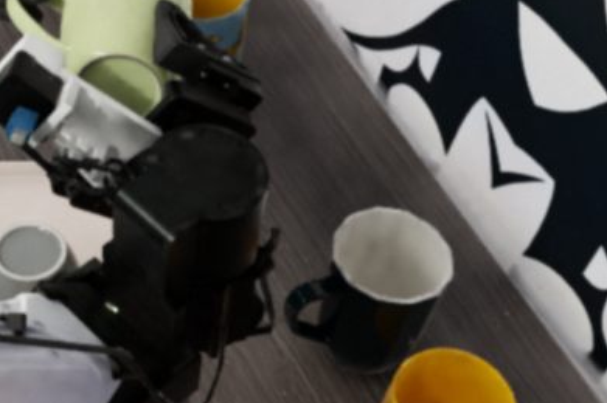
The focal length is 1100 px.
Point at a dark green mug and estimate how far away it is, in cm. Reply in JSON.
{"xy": [391, 289], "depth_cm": 84.2}
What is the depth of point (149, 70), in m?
0.637
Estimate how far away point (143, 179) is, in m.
0.506
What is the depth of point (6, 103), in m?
0.566
